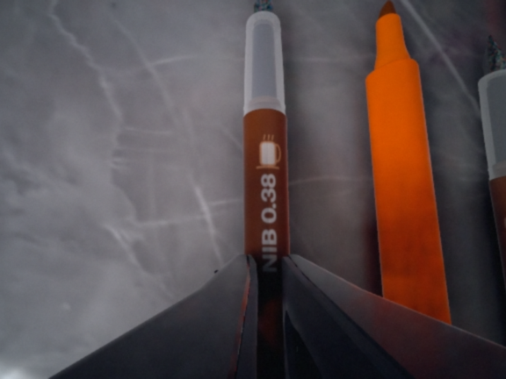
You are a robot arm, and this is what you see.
**Question:** How far away is the orange pen at 402,257 from the hand's fingertips? No need to be exact.
**Answer:** roughly 0.04 m

**Question:** The brown pen at 501,99: nearer than 0.041 m to the end effector's fingertips? (yes/no)
**Answer:** no

